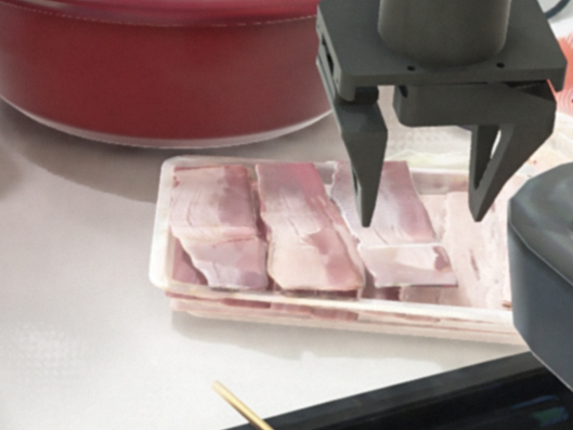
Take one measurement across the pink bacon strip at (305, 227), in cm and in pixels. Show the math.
Physical size ≈ 4.1 cm
Endpoints: (267, 231), (346, 223)
Apparent size = √((346 - 267)² + (231 - 223)²) = 79 px
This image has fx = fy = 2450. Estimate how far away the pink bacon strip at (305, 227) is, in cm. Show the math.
Distance = focal length · physical size / apparent size = 2450 · 4.1 / 79 = 127.2 cm
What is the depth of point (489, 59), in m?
1.072
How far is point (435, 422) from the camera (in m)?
1.047
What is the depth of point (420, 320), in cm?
113.5
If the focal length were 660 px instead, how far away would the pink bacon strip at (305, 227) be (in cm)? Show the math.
Distance = focal length · physical size / apparent size = 660 · 4.1 / 79 = 34.3 cm
